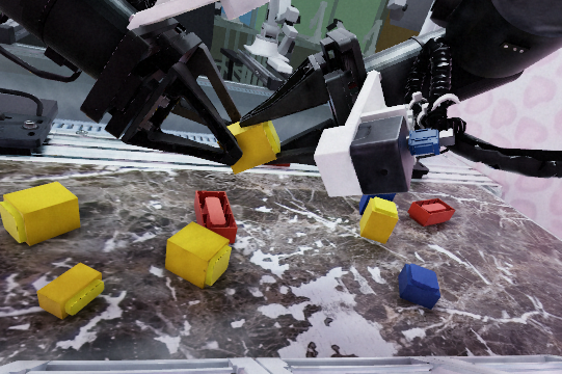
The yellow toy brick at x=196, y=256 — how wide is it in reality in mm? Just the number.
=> 56
